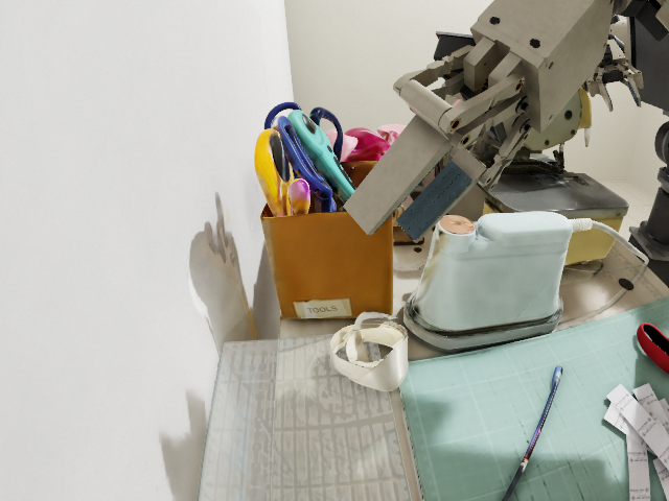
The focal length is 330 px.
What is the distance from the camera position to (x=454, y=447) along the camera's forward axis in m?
0.21

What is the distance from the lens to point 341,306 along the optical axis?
33.3cm

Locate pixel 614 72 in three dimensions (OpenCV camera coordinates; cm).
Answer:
(48.8, -31.1, 37.5)

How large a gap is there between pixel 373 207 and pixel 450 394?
7.48 inches

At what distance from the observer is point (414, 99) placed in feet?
0.39

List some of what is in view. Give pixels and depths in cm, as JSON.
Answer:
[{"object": "cream ribbon coil", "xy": [386, 371], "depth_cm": 26.1}, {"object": "red handled scissors", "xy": [659, 351], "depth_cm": 21.9}, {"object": "mint pressing iron", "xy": [509, 251], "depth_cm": 26.0}, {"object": "white power cord", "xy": [630, 246], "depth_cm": 27.5}]

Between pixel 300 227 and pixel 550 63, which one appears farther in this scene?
pixel 300 227

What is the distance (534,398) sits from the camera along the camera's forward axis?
23.4 cm

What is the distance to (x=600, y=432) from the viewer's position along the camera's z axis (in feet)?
0.62

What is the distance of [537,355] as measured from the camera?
0.27m

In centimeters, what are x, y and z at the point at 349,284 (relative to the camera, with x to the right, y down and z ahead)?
(1.4, 3.2, 31.5)

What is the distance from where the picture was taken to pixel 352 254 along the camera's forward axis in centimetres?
29.4

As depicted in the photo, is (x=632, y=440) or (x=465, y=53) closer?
(x=465, y=53)

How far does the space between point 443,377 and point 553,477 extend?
133 millimetres

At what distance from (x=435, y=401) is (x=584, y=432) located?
14.0 centimetres

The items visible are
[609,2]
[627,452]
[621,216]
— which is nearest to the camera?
[609,2]

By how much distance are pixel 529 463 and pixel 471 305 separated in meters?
0.15

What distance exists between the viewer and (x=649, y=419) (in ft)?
0.56
